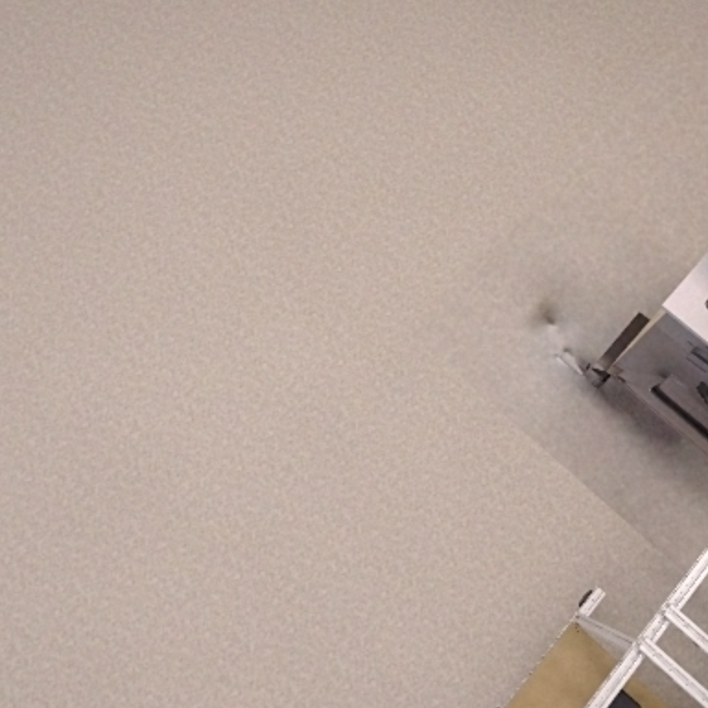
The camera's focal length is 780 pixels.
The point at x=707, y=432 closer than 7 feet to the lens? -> yep
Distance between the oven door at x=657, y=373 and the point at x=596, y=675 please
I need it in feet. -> 2.0 feet
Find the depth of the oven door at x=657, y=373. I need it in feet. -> 4.5 feet
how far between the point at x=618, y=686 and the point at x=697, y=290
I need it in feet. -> 2.0 feet
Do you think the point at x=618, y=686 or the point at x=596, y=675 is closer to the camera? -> the point at x=618, y=686
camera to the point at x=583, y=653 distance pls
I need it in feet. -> 4.9 feet
